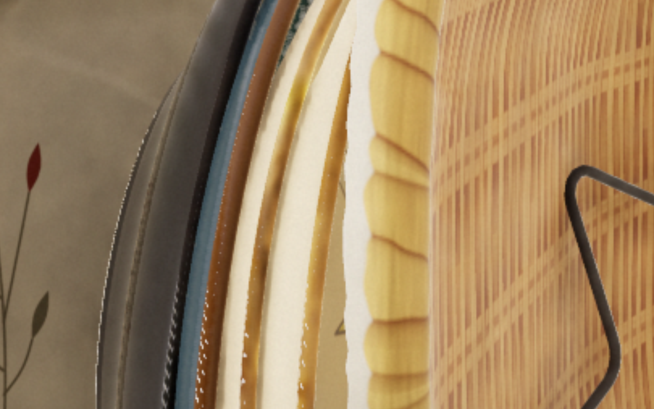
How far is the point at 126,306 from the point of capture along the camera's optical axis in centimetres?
23.4

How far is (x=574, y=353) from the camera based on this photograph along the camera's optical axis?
0.287m

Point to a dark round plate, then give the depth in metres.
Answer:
[155,185], 0.232 metres

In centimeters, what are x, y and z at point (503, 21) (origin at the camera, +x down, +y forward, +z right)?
(-3.3, 22.2, 3.1)

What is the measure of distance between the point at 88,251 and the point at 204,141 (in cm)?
12.9

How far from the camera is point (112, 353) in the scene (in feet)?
0.829

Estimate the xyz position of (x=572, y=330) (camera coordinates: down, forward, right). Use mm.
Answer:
(29, 285, 56)

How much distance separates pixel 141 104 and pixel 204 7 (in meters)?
0.038

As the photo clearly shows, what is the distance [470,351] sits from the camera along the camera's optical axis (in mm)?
225

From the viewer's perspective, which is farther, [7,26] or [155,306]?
[7,26]

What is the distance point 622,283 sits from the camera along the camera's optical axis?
30.6cm

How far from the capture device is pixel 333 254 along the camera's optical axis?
0.228m

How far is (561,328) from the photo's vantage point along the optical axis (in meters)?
0.277

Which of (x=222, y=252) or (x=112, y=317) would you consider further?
(x=112, y=317)

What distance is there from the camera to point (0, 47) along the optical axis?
1.024ft

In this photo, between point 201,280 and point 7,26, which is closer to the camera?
point 201,280

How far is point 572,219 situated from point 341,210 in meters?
0.066

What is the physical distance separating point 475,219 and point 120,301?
2.94 inches
